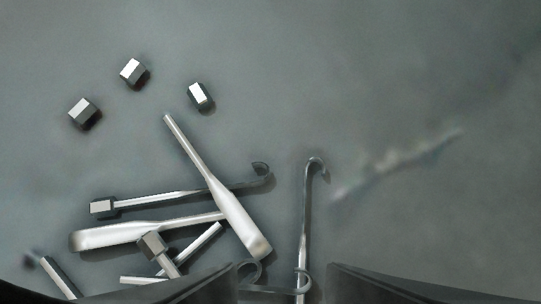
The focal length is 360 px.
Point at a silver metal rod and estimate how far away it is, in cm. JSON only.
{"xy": [126, 233], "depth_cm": 18.7}
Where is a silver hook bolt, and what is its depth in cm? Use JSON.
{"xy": [301, 262], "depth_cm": 18.6}
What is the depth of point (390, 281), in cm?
5.7
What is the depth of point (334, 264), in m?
0.09
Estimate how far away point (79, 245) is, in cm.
18.4
